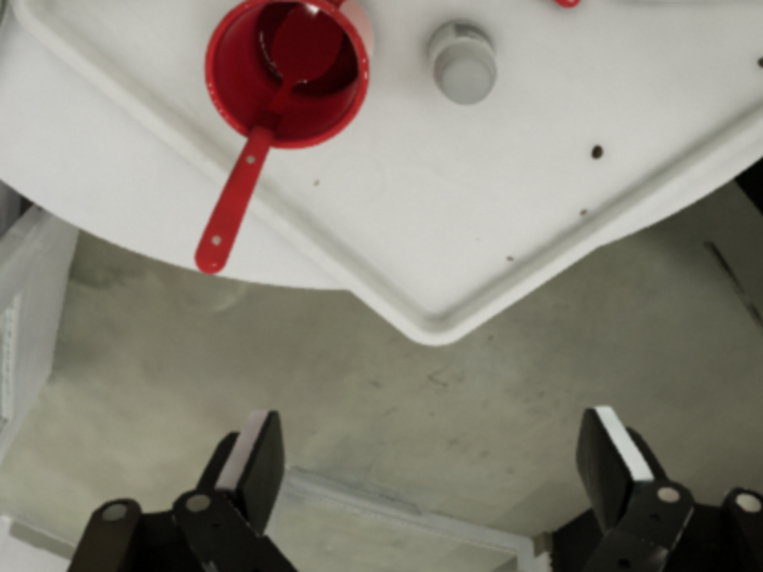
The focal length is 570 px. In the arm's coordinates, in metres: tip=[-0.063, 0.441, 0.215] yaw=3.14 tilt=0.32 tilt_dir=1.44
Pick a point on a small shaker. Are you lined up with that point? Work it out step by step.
Small shaker: at (475, 52)
Spot straight below the gripper: (435, 101)
Gap right in the picture ≈ 0.021 m
Gap up in the picture ≈ 0.051 m
Picture right, in the arm's axes = (cos(yaw), sin(yaw)) = (cos(3.14), sin(3.14)) = (-1.000, 0.002)
Picture up, in the arm's axes = (-sin(yaw), cos(yaw)) = (-0.002, -1.000)
Move = gap right × picture right + gap up × picture up = 0.021 × (-1.000, 0.002) + 0.051 × (-0.002, -1.000) = (-0.021, -0.051) m
New position = tip + move = (-0.063, 0.441) + (-0.021, -0.051) = (-0.084, 0.390) m
Distance to move = √((-0.021)² + (-0.051)²) = 0.055 m
Lined up (within 0.02 m)? 0.055 ≥ 0.02, so no
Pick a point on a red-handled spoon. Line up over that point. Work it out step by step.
Red-handled spoon: at (314, 28)
Spot straight below the gripper: (435, 101)
Gap right in the picture ≈ -0.076 m
Gap up in the picture ≈ 0.055 m
Picture right, in the arm's axes = (cos(yaw), sin(yaw)) = (cos(3.14), sin(3.14)) = (-1.000, 0.002)
Picture up, in the arm's axes = (-sin(yaw), cos(yaw)) = (-0.002, -1.000)
Move = gap right × picture right + gap up × picture up = -0.076 × (-1.000, 0.002) + 0.055 × (-0.002, -1.000) = (0.076, -0.055) m
New position = tip + move = (-0.063, 0.441) + (0.076, -0.055) = (0.013, 0.386) m
Distance to move = √(0.076² + (-0.055)²) = 0.094 m
Lined up before moving (within 0.02 m)? 0.094 ≥ 0.02, so no
